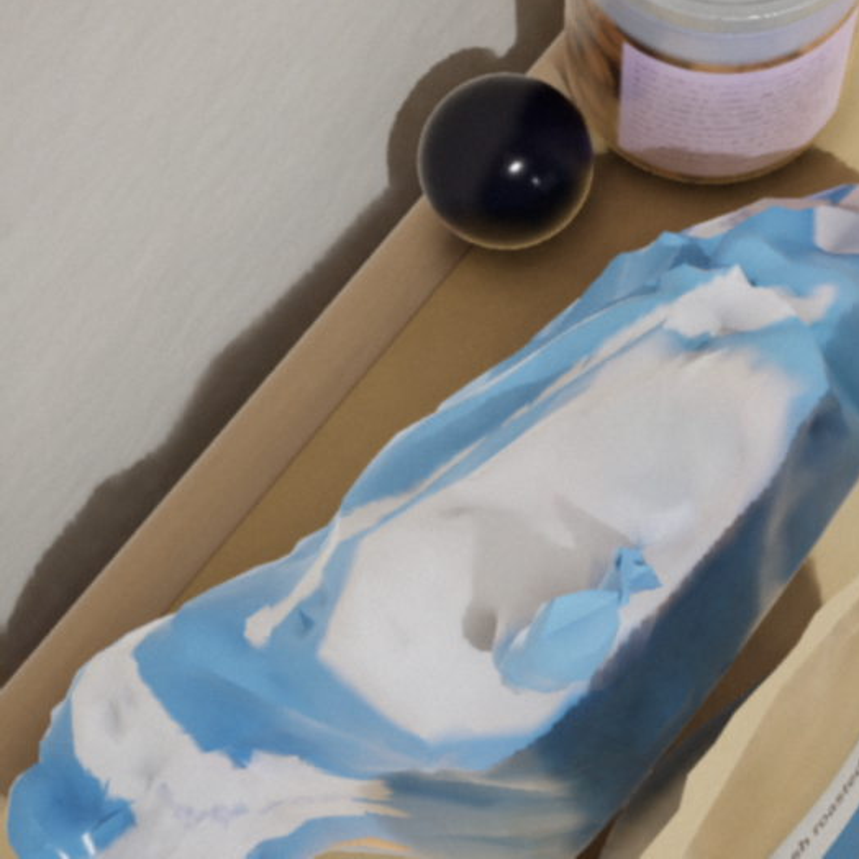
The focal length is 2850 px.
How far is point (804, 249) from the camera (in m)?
0.708
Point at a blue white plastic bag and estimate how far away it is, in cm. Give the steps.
Pixel: (495, 730)
Opposite edges: (411, 425), (663, 755)
Apparent size = √((663 - 411)² + (755 - 425)²) = 415 px
Real size ≈ 9.6 cm
Distance = focal length × real size / apparent size = 2850 × 9.6 / 415 = 65.9 cm
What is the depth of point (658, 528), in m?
0.584
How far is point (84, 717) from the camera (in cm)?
69.0
